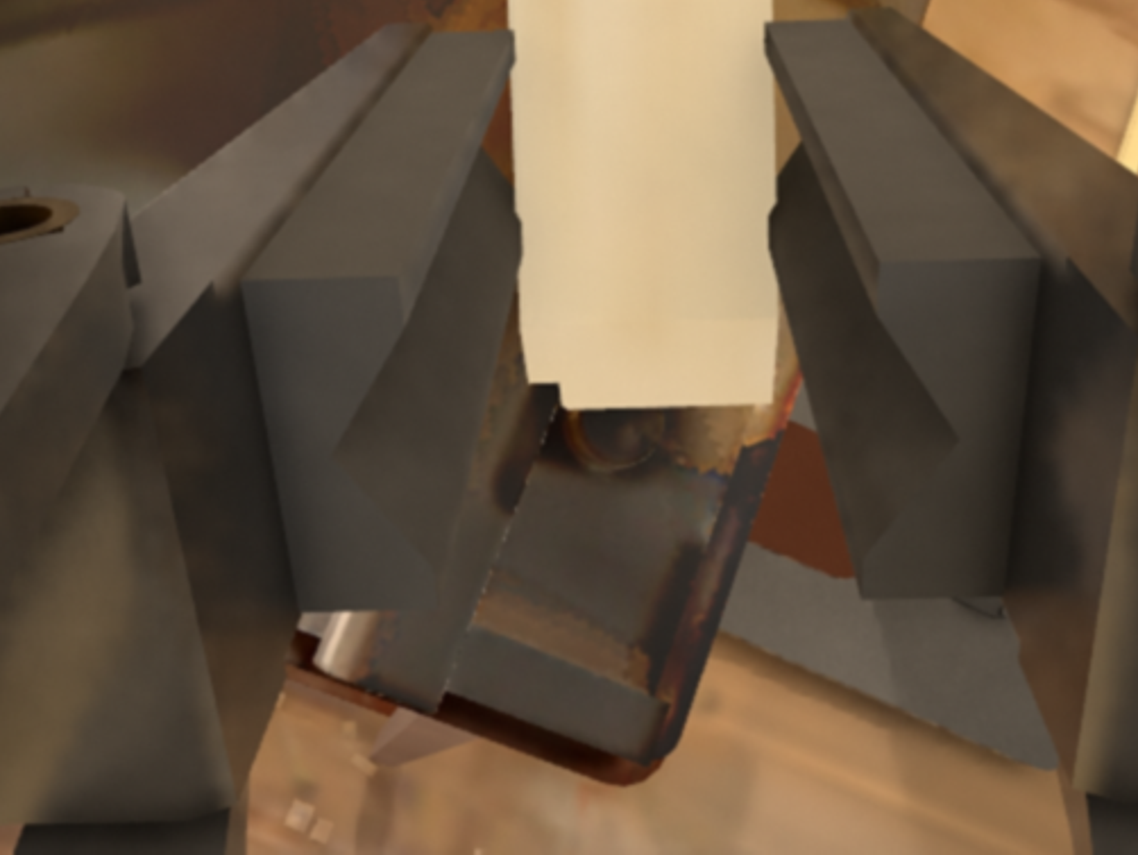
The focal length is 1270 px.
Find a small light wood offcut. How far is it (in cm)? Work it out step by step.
Location: (604, 37)
Opposite edges: (515, 164), (775, 157)
Span in the image = √((775 − 515)² + (164 − 157)²) = 260 px
Actual span ≈ 2.4 cm
Depth = focal length × actual span / span in the image = 1270 × 2.4 / 260 = 11.7 cm
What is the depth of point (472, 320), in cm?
9.2
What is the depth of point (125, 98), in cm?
18.2
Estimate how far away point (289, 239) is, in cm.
6.5
